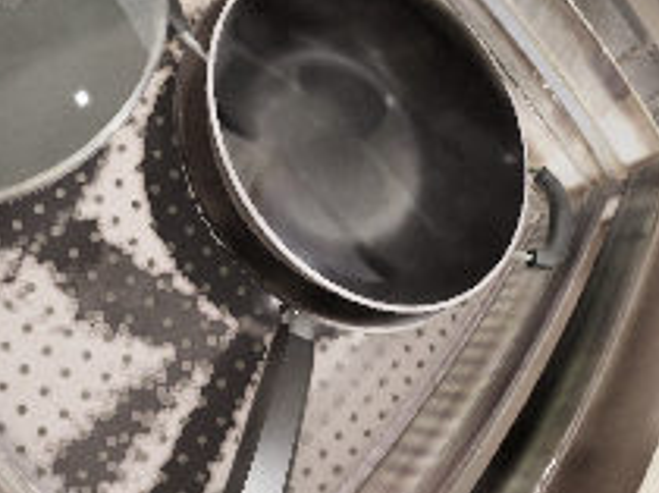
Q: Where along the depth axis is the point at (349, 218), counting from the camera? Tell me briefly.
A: Maybe 37.1 centimetres.
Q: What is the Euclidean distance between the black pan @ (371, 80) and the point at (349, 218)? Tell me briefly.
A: Straight line: 10.7 centimetres.
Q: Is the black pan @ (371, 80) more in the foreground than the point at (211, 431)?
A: No.
